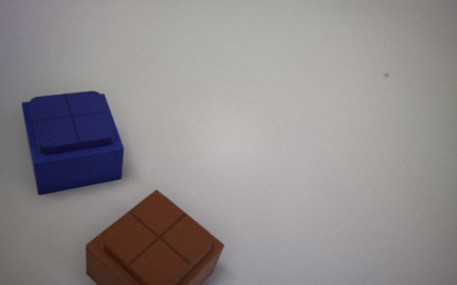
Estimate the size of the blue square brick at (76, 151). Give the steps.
Physical size: about 3.7 cm
Endpoints: (65, 93), (83, 186)
Size in pixels = sqrt((83 - 65)^2 + (186 - 93)^2) = 95 px
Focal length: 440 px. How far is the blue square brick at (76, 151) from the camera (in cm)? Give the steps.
Depth = focal length * physical size / size in pixels = 440 * 3.7 / 95 = 17.1 cm
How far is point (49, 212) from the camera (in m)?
0.162
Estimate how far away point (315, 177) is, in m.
0.205
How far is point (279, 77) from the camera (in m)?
0.252
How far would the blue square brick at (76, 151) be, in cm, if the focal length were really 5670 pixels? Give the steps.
Depth = focal length * physical size / size in pixels = 5670 * 3.7 / 95 = 220.8 cm
